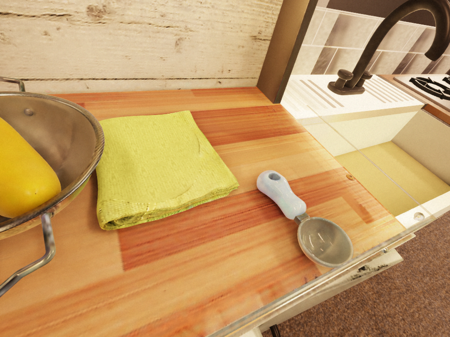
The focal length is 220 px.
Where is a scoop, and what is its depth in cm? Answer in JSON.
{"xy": [328, 243], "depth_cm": 15.9}
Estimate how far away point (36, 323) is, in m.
0.104
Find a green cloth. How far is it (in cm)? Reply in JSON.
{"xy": [175, 175], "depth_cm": 17.3}
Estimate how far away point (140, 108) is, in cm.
23.4
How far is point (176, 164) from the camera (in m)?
0.181
